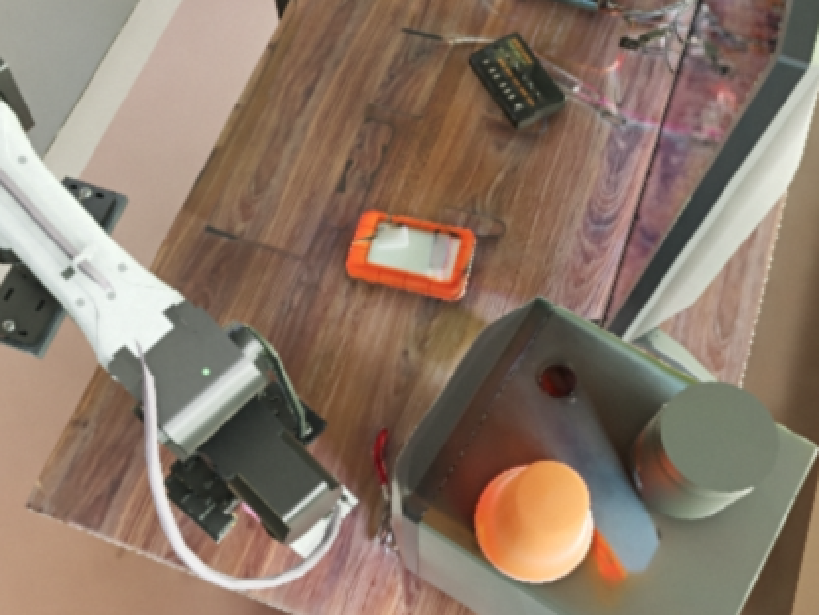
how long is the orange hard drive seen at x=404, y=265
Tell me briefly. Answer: Roughly 129 mm.
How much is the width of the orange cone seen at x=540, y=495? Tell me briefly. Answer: About 71 mm across.
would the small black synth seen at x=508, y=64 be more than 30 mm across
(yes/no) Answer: Yes
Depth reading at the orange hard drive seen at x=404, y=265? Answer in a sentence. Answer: It's about 910 mm away.
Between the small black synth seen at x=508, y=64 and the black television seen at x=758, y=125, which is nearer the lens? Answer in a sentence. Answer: The nearer one is the black television.
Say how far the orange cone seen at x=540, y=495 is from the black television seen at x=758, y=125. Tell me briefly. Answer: Best guess: 244 mm.
